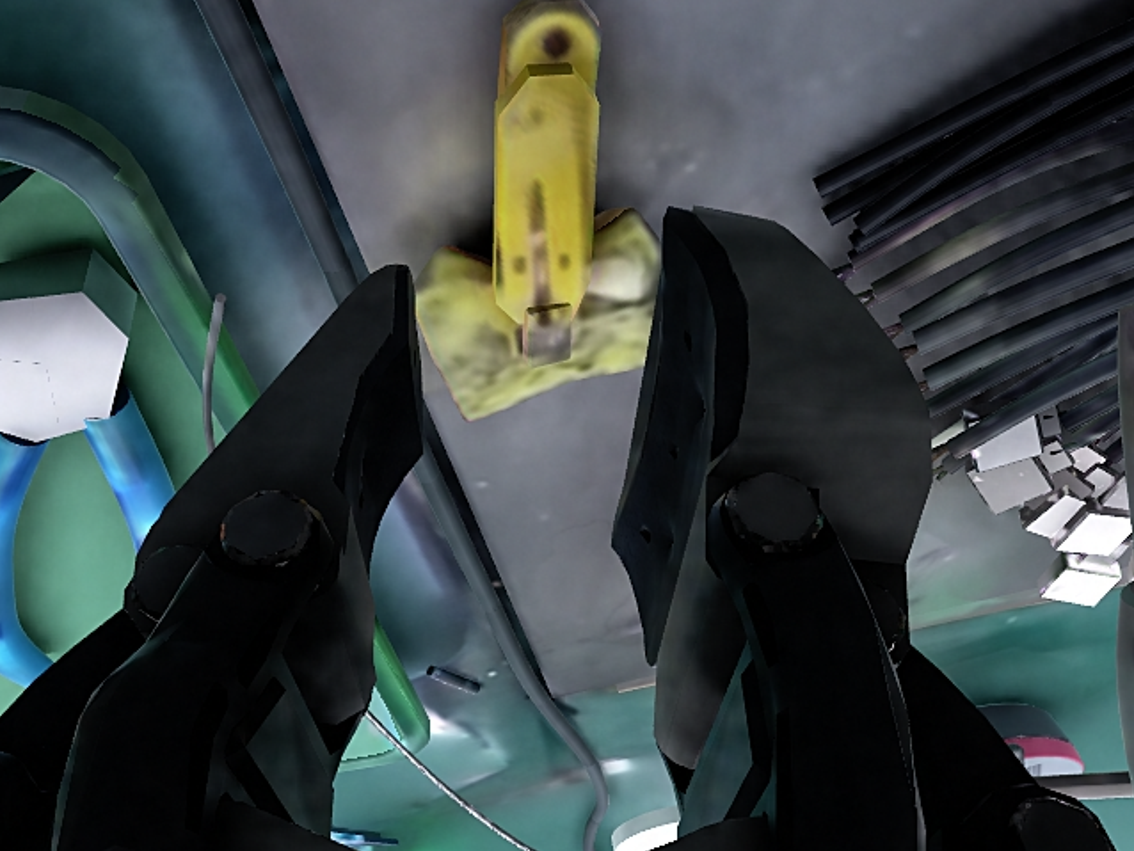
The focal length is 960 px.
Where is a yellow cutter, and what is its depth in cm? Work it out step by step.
Location: (557, 238)
Endpoints: (494, 175), (595, 179)
Size in pixels = sqrt((595 - 494)^2 + (179 - 175)^2) = 101 px
Physical size ≈ 1.6 cm
Distance = focal length * physical size / size in pixels = 960 * 1.6 / 101 = 15.2 cm
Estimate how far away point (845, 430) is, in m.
0.082
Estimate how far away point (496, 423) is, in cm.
20.5
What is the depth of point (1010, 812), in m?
0.077
